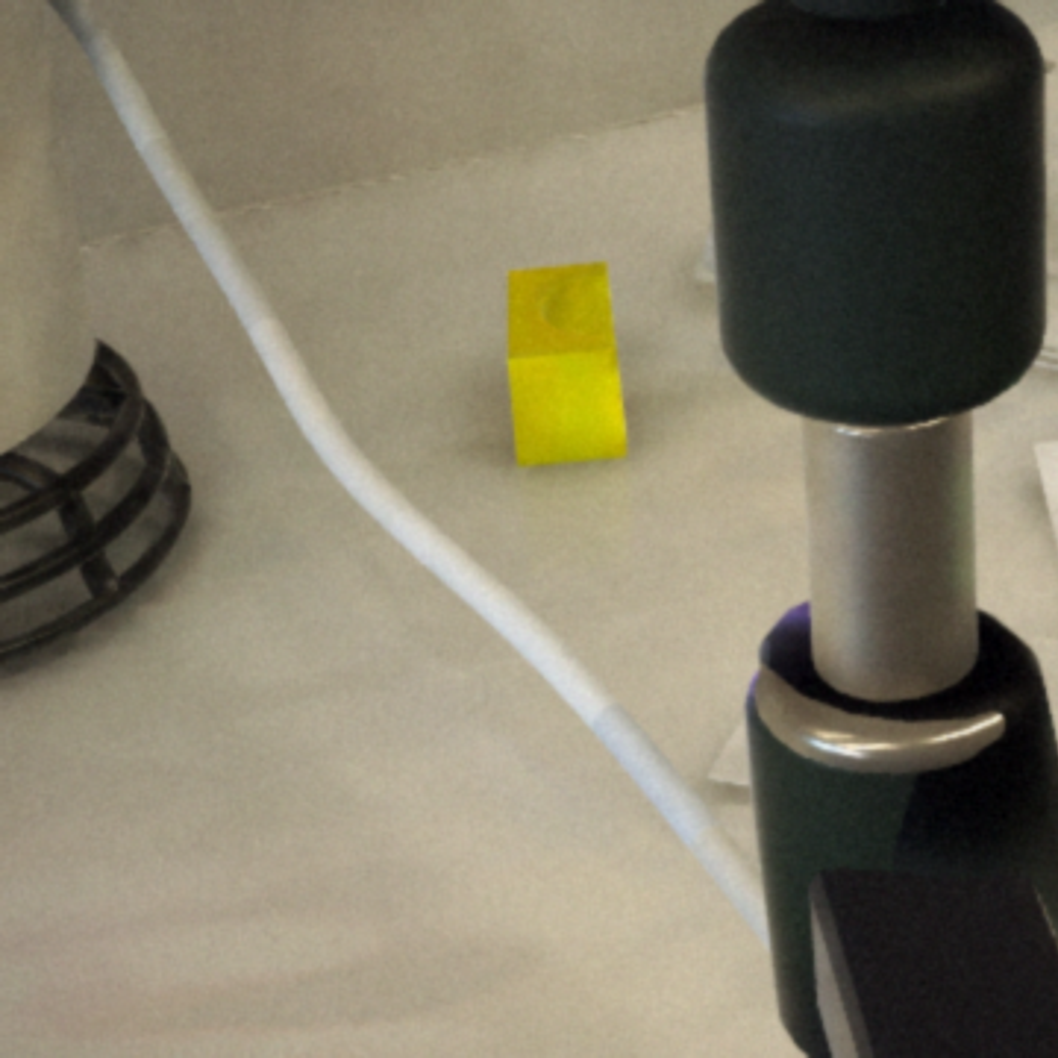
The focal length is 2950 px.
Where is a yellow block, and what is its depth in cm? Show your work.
Location: (548, 427)
Edge pixels: (508, 369), (616, 359)
Size in pixels = √((616 - 508)² + (369 - 359)²) = 108 px
Real size ≈ 2.9 cm
Distance from the camera = focal length × real size / size in pixels = 2950 × 2.9 / 108 = 79.2 cm
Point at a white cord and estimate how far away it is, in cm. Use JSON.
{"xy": [603, 715], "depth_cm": 55.5}
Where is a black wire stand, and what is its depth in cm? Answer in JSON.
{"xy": [107, 409], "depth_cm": 74.9}
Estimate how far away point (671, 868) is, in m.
0.627
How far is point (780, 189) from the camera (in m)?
0.234
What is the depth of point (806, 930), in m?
0.270
